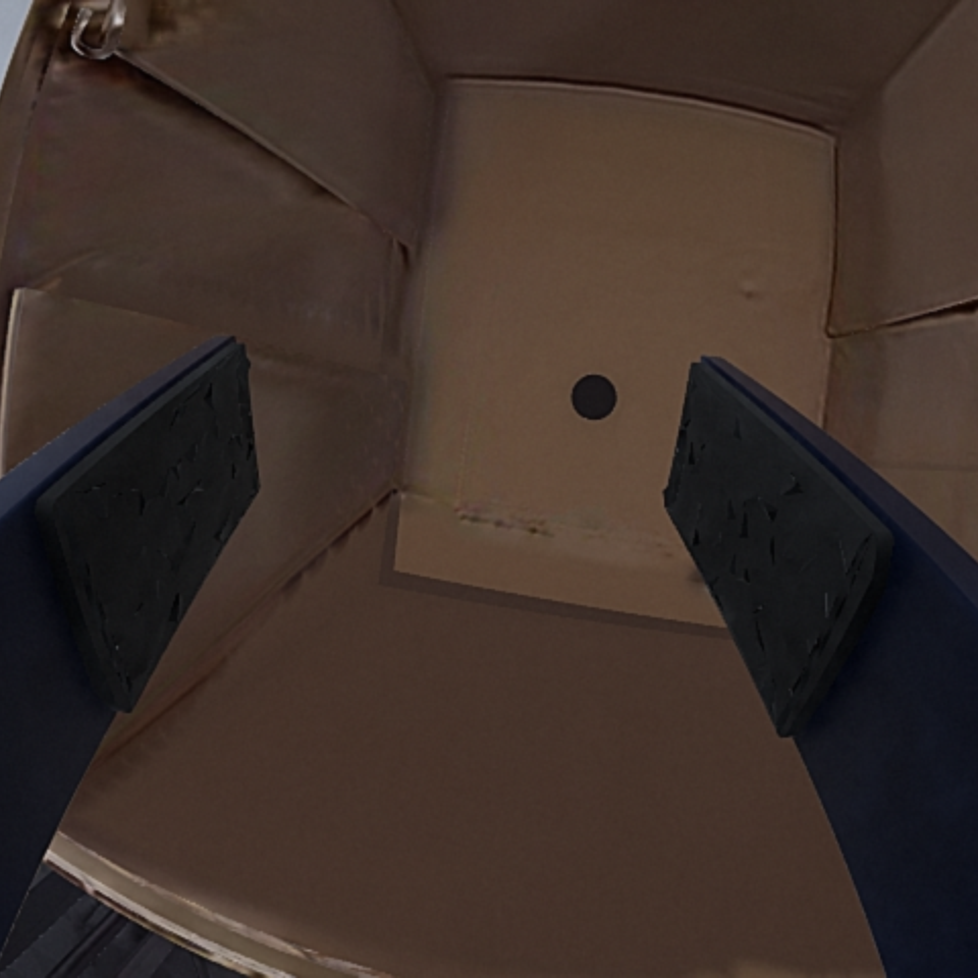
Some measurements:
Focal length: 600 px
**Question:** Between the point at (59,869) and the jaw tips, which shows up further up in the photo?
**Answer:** The jaw tips are further up in the photo.

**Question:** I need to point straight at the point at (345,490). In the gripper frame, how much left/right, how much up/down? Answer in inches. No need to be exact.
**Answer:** Aligning the claw with the point at (345,490) in the gripper's own frame takes 2 in to the left and 5 in down.

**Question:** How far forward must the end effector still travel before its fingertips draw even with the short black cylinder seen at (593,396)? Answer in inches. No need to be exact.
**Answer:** 10 in.

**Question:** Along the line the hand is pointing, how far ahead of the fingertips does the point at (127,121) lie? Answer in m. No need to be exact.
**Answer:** Approximately 0.08 m.

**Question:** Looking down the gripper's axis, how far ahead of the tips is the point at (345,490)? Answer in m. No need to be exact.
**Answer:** 0.19 m or so.

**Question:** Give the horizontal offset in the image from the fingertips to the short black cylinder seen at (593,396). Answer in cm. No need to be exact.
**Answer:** Looks like 8 cm to the right.

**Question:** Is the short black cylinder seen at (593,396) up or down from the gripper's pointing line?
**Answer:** Move down.

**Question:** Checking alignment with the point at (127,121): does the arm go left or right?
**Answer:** Left, that's it.

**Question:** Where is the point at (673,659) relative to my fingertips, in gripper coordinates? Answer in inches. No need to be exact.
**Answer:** It's 5 in to the right, 8 in down and 6 in forward.

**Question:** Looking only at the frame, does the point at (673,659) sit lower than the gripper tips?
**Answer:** Yes.

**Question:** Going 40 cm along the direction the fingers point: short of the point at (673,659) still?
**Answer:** No

